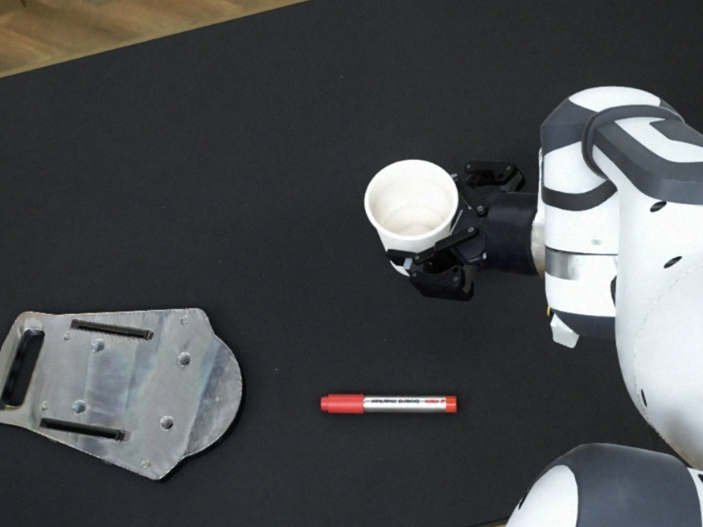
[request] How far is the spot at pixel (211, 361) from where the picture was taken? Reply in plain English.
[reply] The spot at pixel (211, 361) sits about 41.2 in away.
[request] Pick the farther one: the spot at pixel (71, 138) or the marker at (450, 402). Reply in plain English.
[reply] The spot at pixel (71, 138) is further away.
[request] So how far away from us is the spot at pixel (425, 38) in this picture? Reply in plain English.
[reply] Depth: 47.8 in.
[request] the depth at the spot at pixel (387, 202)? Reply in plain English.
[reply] The depth is 39.1 in.
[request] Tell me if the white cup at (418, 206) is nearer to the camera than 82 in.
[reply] yes
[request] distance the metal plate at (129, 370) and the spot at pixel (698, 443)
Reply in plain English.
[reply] It comes to 29.3 in.
